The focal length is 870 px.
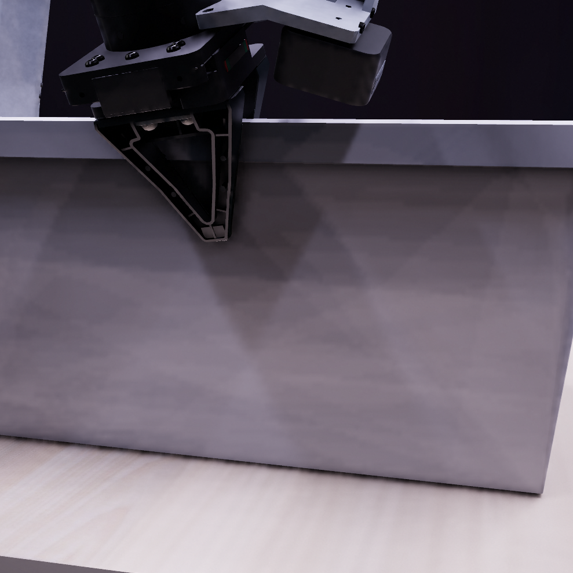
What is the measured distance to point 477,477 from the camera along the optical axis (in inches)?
17.09

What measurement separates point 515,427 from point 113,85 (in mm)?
245

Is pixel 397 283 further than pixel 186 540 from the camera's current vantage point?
Yes

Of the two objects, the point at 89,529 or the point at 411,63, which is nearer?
the point at 89,529

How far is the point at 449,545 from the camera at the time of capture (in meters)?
0.378

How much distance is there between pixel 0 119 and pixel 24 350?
5.00 inches

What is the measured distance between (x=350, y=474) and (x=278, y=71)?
21.3cm

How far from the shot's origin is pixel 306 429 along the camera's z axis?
45.2 centimetres

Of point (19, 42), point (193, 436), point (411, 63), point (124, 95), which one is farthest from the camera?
point (411, 63)

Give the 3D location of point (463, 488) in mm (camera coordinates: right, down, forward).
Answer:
(90, 102, 439)

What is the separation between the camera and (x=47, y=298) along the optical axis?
47.1cm

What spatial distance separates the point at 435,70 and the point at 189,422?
155.3cm

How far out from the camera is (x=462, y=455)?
433mm

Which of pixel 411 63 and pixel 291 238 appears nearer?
pixel 291 238

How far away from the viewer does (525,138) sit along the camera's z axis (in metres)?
0.374

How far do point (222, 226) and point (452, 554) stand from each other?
0.607 feet

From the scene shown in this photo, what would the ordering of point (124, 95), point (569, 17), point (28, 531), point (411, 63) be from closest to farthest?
point (124, 95) → point (28, 531) → point (569, 17) → point (411, 63)

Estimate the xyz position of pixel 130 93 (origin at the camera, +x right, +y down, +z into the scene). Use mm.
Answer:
(-64, -79, 358)

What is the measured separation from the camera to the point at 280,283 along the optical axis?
0.433 meters

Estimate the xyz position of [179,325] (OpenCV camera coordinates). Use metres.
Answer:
(-0.056, 0.020, 0.454)

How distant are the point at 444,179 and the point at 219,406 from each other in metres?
0.168

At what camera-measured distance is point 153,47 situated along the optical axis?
1.209ft

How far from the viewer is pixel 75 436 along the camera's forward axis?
0.490m
